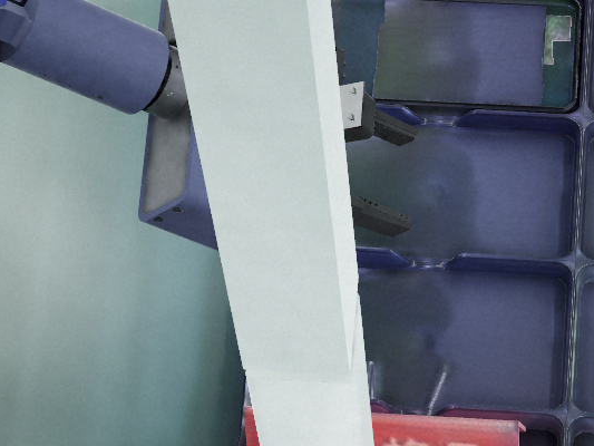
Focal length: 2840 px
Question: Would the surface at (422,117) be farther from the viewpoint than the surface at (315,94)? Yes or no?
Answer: yes

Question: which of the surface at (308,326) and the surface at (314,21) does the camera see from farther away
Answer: surface at (308,326)

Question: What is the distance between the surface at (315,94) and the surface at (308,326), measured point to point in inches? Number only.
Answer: 7.9

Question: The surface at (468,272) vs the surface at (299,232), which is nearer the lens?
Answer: surface at (299,232)

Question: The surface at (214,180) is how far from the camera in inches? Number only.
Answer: 40.5

